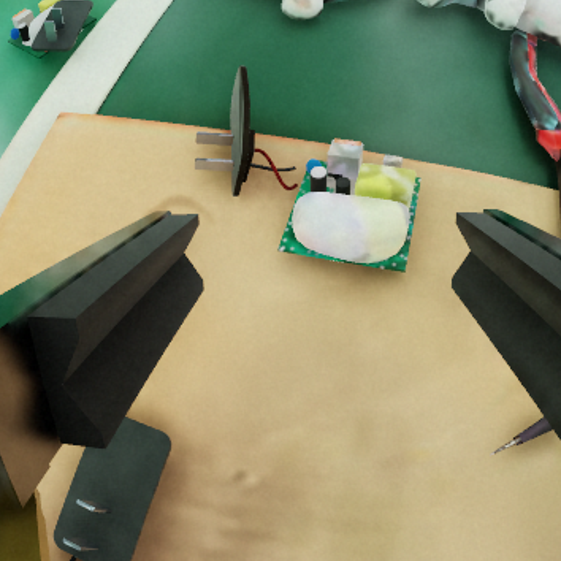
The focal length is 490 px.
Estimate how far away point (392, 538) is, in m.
0.133
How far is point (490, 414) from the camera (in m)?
0.156
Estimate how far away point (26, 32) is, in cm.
25.1
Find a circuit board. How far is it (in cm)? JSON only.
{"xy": [328, 211], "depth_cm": 16.3}
